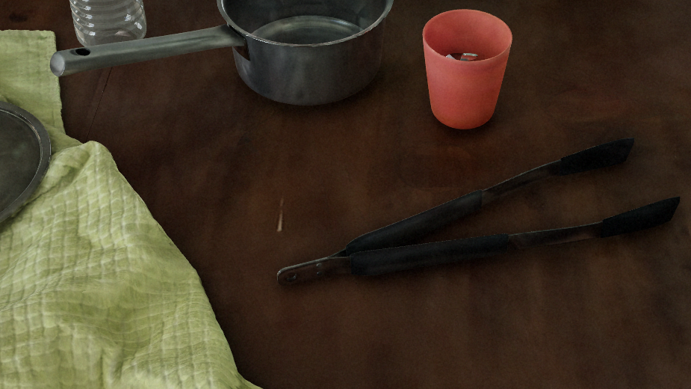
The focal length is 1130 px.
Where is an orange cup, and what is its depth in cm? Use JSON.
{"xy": [456, 92], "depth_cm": 95.1}
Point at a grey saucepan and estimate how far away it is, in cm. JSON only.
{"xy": [308, 40], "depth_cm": 106.8}
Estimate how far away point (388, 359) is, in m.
0.80
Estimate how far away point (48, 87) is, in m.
1.00
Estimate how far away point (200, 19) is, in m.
1.10
